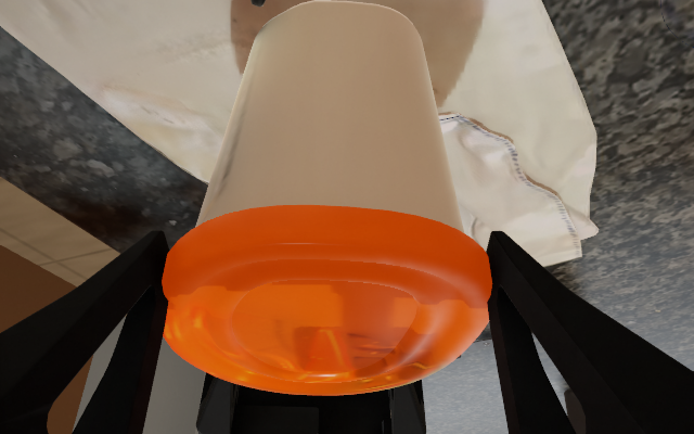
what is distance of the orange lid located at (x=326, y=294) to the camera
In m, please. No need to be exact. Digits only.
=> 0.15
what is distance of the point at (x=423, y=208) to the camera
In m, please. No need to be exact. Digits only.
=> 0.14
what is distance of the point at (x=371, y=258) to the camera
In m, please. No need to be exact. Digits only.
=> 0.13
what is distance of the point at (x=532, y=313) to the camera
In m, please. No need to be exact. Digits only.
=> 0.11
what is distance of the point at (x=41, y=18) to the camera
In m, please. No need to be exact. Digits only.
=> 0.24
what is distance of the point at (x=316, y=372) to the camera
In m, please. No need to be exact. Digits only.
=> 0.21
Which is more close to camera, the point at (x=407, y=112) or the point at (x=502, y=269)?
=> point at (x=502, y=269)
